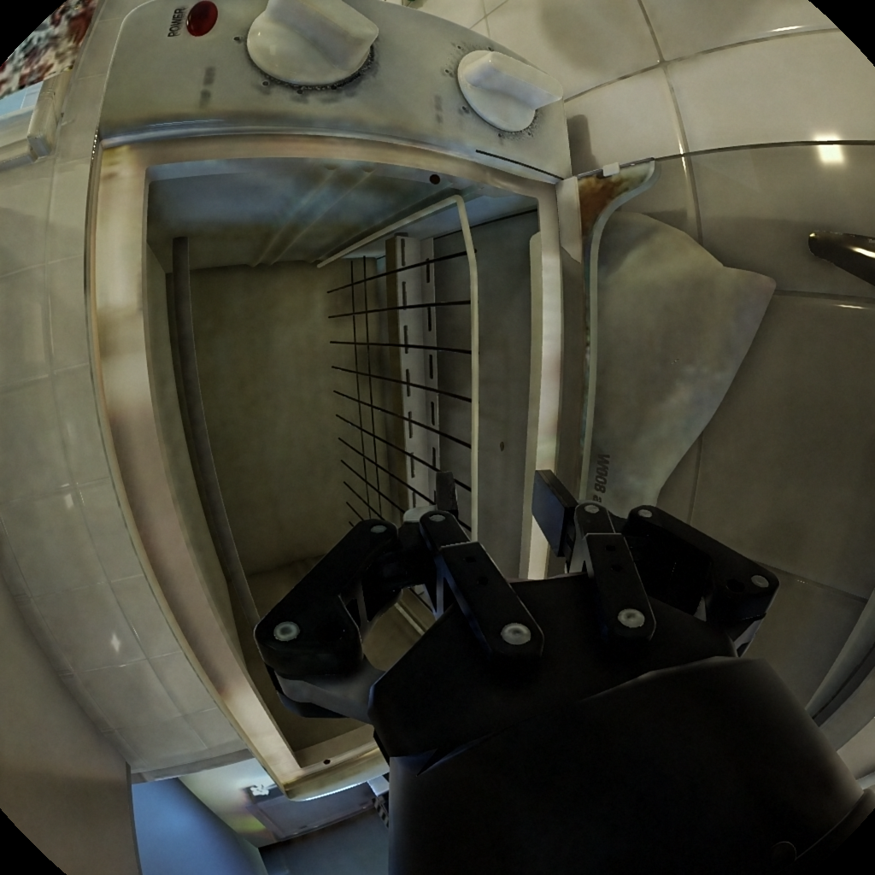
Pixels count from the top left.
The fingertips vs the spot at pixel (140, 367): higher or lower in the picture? The fingertips are lower in the picture.
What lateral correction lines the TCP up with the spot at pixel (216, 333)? Probably 7.3 inches left.
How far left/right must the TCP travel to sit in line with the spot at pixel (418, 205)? Looks like 1.3 inches left.
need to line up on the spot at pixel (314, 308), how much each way Approximately 4.6 inches left and 3.2 inches up.
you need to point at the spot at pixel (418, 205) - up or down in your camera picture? Up, toward the spot at pixel (418, 205).
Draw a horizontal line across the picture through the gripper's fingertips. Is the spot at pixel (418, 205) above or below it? The spot at pixel (418, 205) appears above the gripper's fingertips in the picture.
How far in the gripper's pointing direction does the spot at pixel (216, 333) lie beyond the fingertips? 4.8 inches in the pointing direction.
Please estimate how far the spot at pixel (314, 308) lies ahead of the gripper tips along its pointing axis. Roughly 6.4 inches ahead of the tips.
